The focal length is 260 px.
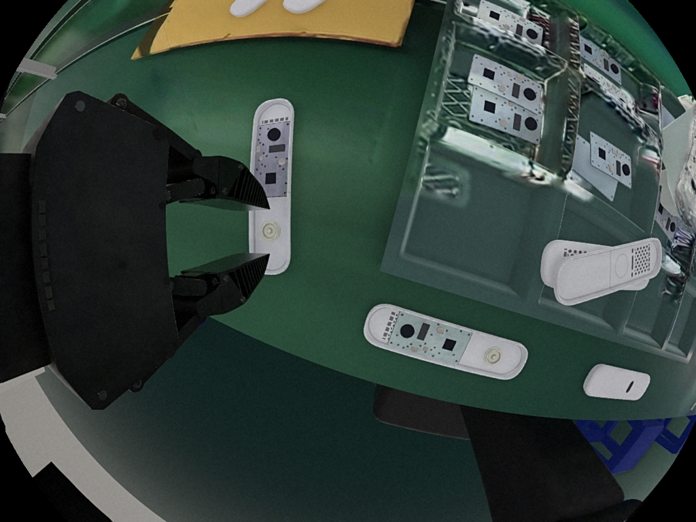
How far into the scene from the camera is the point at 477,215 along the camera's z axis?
0.184 m

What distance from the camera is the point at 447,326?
0.198m

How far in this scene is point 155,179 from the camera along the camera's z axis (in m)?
0.063

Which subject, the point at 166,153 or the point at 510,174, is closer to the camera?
the point at 166,153

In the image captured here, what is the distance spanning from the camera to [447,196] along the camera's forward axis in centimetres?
18.6

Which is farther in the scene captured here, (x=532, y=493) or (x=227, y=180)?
(x=532, y=493)

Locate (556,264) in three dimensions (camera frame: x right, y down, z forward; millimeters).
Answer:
(153, 2, 151)

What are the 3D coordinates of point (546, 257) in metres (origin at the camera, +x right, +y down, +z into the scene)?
(0.143, -0.002, 0.154)

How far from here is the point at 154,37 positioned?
0.190 metres

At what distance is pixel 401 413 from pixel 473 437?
0.378m

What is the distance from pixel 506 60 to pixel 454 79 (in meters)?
0.057

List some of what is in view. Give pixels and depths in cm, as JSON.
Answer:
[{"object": "clear plastic tray", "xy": [492, 185], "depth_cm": 17.9}, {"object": "white remote case", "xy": [278, 207], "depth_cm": 20.9}, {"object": "circuit board", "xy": [434, 334], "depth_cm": 20.1}]

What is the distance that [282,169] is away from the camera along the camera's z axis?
20.3 centimetres

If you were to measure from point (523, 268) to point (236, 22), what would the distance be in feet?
1.159

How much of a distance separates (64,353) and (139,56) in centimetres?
40.2

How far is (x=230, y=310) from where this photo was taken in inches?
5.18

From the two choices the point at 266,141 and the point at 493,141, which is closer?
the point at 493,141

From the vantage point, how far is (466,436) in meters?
0.710
